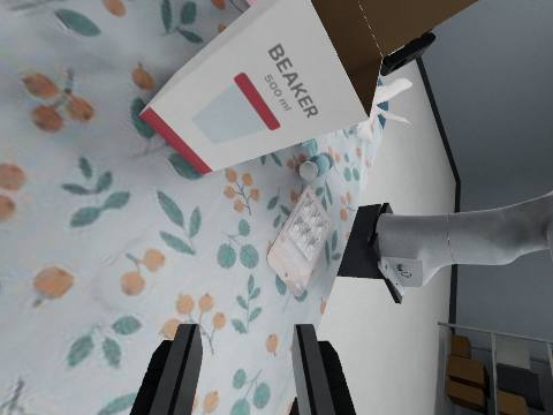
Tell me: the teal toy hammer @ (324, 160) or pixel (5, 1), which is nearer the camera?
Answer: pixel (5, 1)
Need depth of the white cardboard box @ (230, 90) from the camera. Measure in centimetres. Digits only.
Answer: 20.3
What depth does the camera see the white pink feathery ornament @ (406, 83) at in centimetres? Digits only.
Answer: 60.3
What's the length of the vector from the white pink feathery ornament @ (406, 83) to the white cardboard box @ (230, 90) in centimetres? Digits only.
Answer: 54.4
